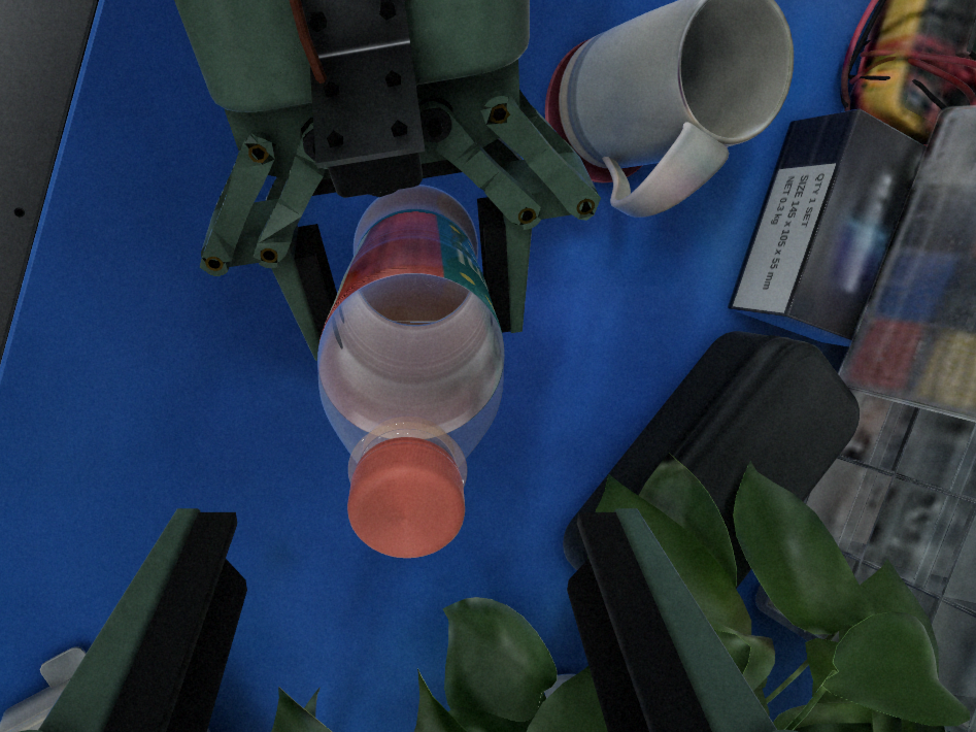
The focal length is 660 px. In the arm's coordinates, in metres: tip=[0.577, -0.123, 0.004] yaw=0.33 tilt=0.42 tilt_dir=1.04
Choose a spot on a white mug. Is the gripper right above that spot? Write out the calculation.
White mug: at (613, 115)
Spot straight below the gripper: (395, 505)
Gap right in the image: about 0.187 m
Gap up in the image: about 0.127 m
Image right, in the arm's axes = (cos(yaw), sin(yaw)) = (cos(0.33), sin(0.33)) = (0.946, 0.324)
Image up, in the arm's axes = (-sin(yaw), cos(yaw)) = (-0.324, 0.946)
Move = gap right * image right + gap up * image up = 0.187 * (0.946, 0.324) + 0.127 * (-0.324, 0.946) = (0.136, 0.181) m
New position = tip + move = (0.577, -0.123) + (0.136, 0.181) = (0.713, 0.058) m
Distance to move = sqrt(0.136^2 + 0.181^2) = 0.226 m
Lined up (within 0.02 m)? 0.226 >= 0.02, so no
